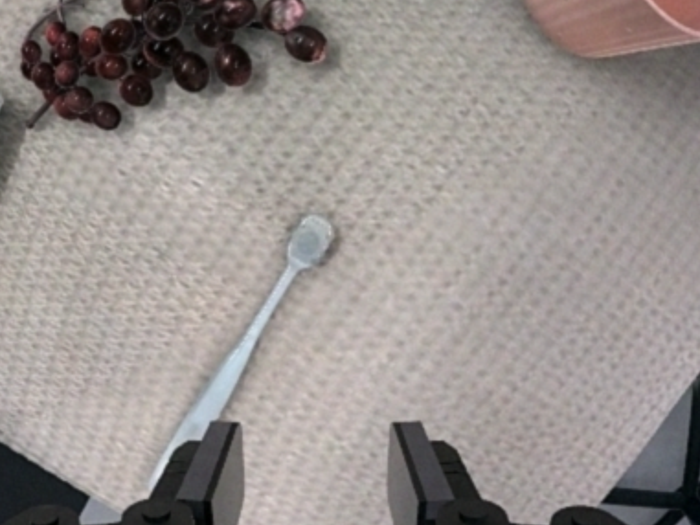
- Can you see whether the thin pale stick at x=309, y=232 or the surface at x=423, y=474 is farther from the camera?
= thin pale stick at x=309, y=232
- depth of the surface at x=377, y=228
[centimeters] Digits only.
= 28.0
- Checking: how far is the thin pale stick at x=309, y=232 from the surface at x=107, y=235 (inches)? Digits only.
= 4.0
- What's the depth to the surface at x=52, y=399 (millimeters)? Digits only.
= 285
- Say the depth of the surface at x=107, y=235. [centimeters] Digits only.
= 26.9
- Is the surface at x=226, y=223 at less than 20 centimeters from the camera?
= No.
